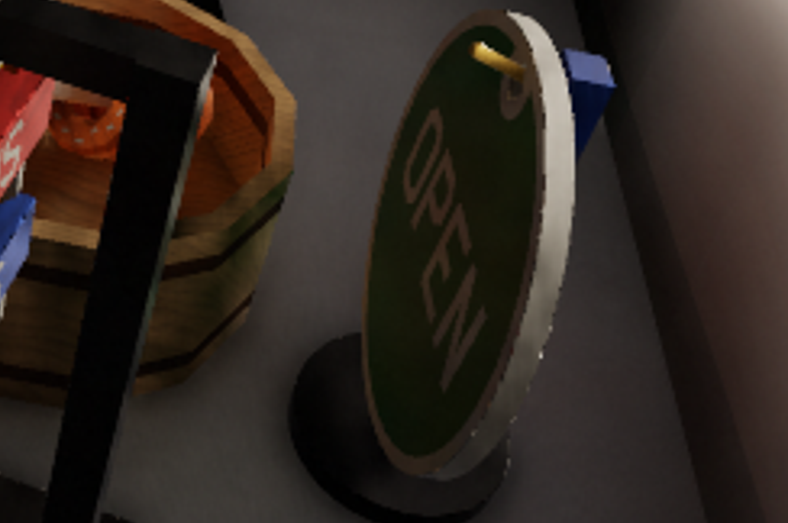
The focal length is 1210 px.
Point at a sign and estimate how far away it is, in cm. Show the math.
Position in the image: (469, 288)
Edge pixels: (430, 477), (507, 13)
Apparent span = √((507 - 430)² + (477 - 13)²) = 470 px
Actual span ≈ 13.0 cm
Distance = focal length · actual span / apparent span = 1210 · 13.0 / 470 = 33.5 cm
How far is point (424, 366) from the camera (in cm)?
35.0
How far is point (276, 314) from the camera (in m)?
0.449
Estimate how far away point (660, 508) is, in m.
0.417
